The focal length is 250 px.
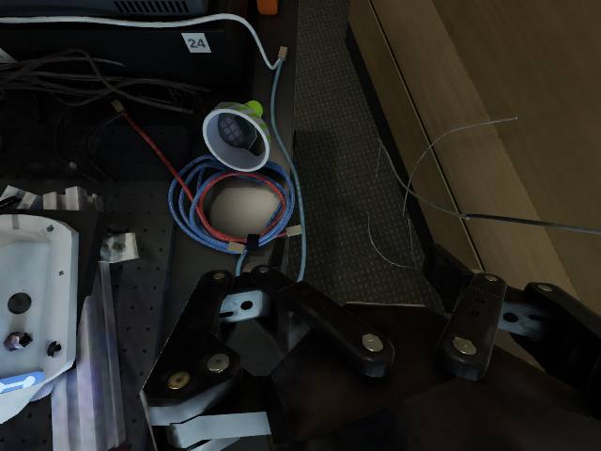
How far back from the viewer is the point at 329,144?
47.62 inches

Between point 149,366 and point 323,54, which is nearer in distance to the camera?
point 149,366

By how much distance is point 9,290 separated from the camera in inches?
9.43

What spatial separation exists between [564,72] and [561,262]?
1.175 feet

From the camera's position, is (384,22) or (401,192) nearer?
(384,22)

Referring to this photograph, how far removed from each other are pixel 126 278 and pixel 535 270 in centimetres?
81.0

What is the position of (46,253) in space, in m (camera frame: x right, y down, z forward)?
(-0.280, 0.031, 0.278)

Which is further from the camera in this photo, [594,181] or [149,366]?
[594,181]

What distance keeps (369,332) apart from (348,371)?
0.013 meters

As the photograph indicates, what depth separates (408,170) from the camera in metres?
1.029

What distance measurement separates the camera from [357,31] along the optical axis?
3.803ft

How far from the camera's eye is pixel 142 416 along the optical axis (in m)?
0.299

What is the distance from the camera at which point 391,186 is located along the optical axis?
1.155 meters

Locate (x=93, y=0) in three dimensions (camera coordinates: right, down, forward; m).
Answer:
(-0.240, -0.261, 0.292)

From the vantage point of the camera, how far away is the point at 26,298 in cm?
25.2

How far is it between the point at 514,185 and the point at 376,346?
704 millimetres

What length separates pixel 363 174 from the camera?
1.171 meters

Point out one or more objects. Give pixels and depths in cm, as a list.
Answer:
- laptop (36, 8): 30.3 cm
- white green handheld gadget (221, 131): 35.1 cm
